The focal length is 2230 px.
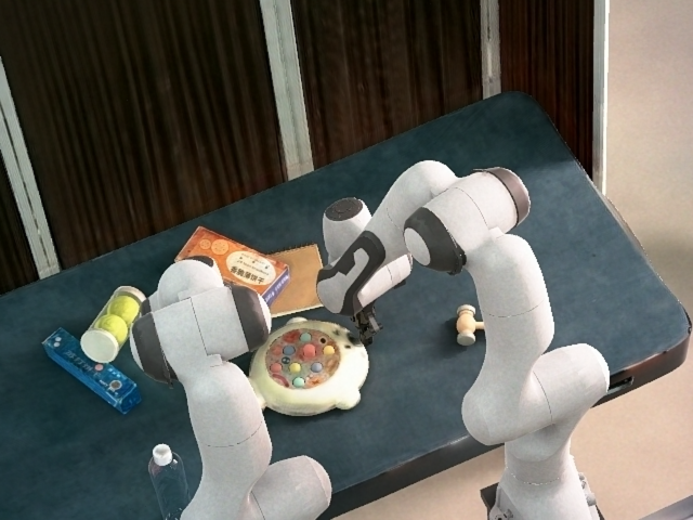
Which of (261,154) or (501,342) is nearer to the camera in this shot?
(501,342)

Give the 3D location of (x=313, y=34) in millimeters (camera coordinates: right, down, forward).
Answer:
(-69, -472, 4674)

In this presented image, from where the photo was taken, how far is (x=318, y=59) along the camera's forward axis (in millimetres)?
4739

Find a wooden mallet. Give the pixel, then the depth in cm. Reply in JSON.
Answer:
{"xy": [469, 325], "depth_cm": 416.8}

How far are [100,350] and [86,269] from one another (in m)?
0.27

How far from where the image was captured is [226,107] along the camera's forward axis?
4701 mm

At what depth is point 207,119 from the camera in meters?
4.69

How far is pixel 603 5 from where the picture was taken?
161.31 inches

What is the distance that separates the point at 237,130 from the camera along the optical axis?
4.77 m

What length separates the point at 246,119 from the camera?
15.632ft

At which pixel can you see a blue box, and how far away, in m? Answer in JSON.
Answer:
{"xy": [80, 368], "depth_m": 4.165}

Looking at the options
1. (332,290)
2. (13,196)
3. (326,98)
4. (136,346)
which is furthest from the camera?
(326,98)

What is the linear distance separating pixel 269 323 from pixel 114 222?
1359mm

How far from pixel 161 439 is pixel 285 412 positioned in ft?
0.77

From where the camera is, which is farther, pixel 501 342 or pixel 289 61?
pixel 289 61

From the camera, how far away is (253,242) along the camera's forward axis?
172.12 inches

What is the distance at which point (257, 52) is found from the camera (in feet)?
15.22

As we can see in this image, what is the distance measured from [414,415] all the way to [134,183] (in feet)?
3.08

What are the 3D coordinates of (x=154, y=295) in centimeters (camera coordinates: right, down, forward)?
(-31.5, 5.8, 365.6)
